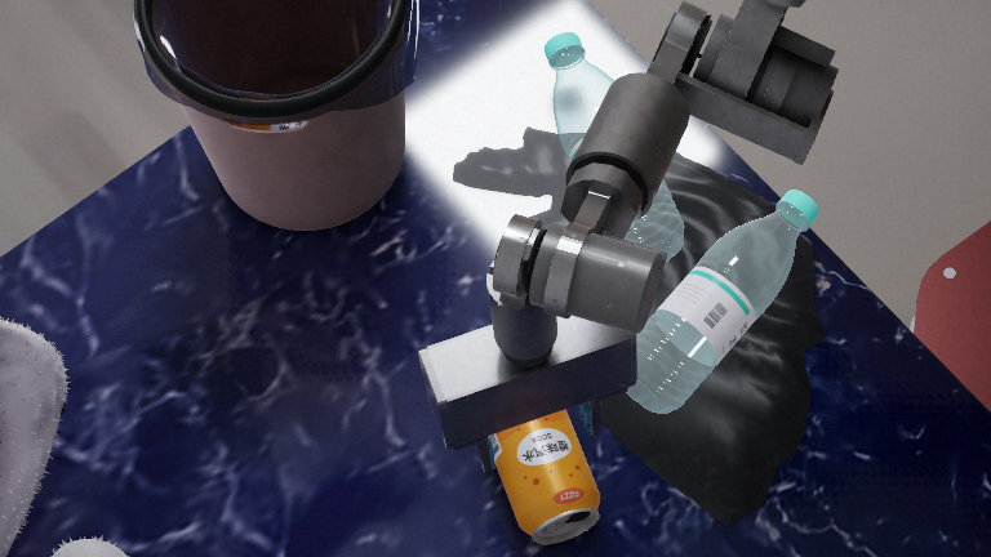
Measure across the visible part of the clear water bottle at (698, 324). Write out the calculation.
True size ≈ 19.9 cm
Edge pixels: (633, 399), (797, 210)
Size in pixels = sqrt((797 - 633)^2 + (399 - 210)^2) = 250 px
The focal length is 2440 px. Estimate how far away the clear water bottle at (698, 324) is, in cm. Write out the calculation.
Distance from the camera = focal length * true size / size in pixels = 2440 * 19.9 / 250 = 194.2 cm
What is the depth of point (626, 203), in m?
1.568
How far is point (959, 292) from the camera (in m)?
2.440
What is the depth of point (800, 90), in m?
1.678
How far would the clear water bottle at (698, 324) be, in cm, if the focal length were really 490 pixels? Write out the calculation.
Distance from the camera = focal length * true size / size in pixels = 490 * 19.9 / 250 = 39.0 cm
